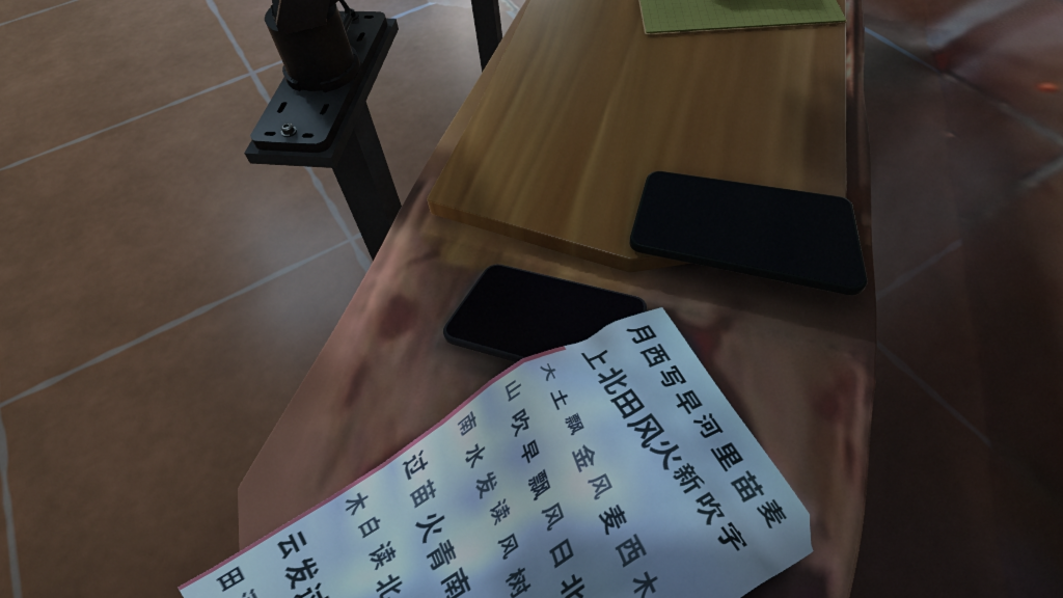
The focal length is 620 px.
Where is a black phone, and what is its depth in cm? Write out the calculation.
Pixel: (803, 236)
Edge pixels: (638, 204), (861, 249)
Apparent size = √((861 − 638)² + (249 − 204)²) = 227 px
Actual size ≈ 16.0 cm
Depth = focal length × actual size / apparent size = 620 × 16.0 / 227 = 43.7 cm
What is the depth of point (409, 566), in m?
0.358
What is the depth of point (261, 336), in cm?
101.4
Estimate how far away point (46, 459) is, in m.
0.913
